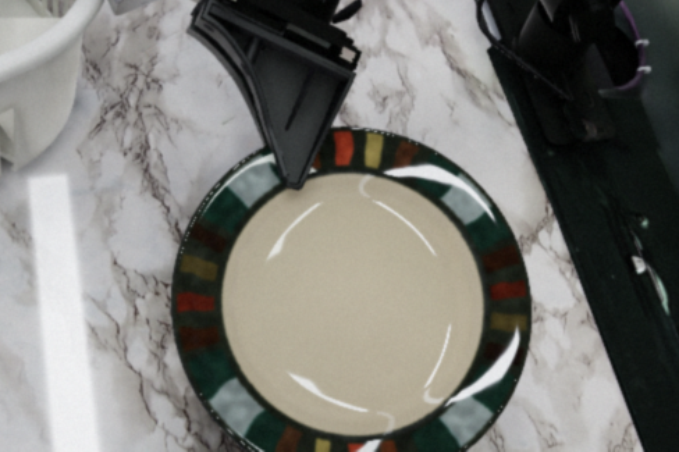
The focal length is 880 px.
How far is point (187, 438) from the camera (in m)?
0.578
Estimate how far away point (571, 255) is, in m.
0.726
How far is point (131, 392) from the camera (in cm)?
58.5
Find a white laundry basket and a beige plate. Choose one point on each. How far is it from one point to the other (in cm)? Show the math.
White laundry basket: at (27, 50), depth ≈ 51.4 cm
Beige plate: at (273, 334), depth ≈ 53.1 cm
Difference in the image plane ≈ 22.0 cm
Depth difference = 53.1 - 51.4 = 1.7 cm
Distance = √(difference in the image plane² + depth difference²) = √(22.0² + 1.7²) = 22.1 cm
